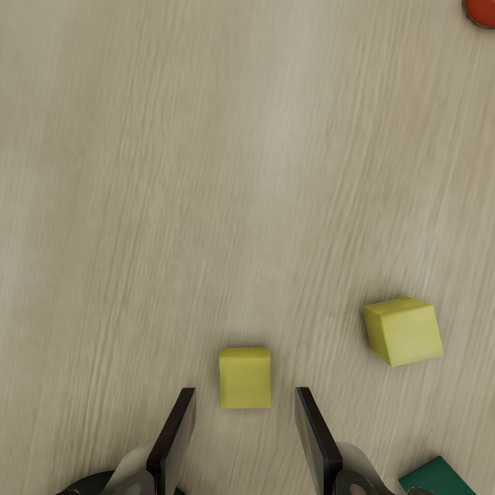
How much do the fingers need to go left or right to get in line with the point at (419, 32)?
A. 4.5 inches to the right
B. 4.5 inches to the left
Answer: A
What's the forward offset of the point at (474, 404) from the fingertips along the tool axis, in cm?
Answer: 1.4 centimeters
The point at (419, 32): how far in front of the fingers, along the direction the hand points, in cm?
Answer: 1.1 centimeters
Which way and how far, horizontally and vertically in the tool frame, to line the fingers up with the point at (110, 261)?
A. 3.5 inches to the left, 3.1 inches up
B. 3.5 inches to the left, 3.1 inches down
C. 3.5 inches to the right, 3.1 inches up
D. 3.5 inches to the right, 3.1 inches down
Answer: A
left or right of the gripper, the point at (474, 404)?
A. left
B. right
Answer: B
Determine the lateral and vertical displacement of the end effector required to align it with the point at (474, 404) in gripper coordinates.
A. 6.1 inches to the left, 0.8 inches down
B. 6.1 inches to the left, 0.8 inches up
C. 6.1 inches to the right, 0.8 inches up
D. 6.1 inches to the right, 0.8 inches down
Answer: D
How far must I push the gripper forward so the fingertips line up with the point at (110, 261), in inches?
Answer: 0.5 inches
